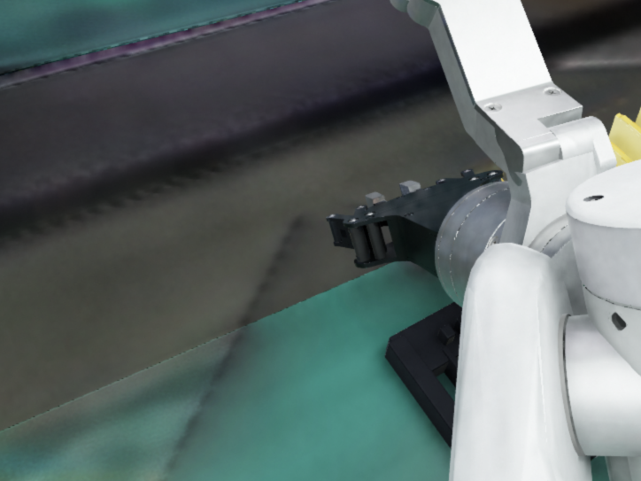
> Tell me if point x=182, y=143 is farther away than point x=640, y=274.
yes
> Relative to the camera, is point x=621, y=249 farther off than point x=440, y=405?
no
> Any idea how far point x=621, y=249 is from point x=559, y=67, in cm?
68.7 cm
